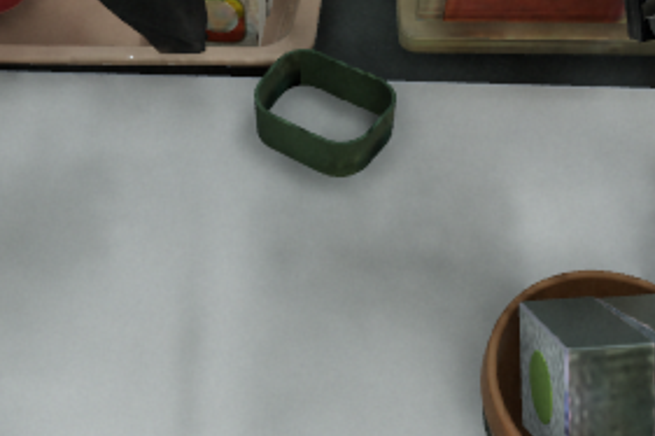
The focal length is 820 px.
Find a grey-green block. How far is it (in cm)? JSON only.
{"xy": [565, 383], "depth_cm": 18.6}
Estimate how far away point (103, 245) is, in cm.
27.0
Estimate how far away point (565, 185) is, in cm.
28.8
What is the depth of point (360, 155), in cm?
28.1
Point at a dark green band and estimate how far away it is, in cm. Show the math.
Pixel: (360, 92)
Endpoints: (256, 85), (388, 141)
Span in pixels = sqrt((388 - 256)**2 + (141 - 85)**2) = 143 px
Actual span ~ 5.1 cm
Distance = focal length * actual span / span in pixels = 820 * 5.1 / 143 = 29.2 cm
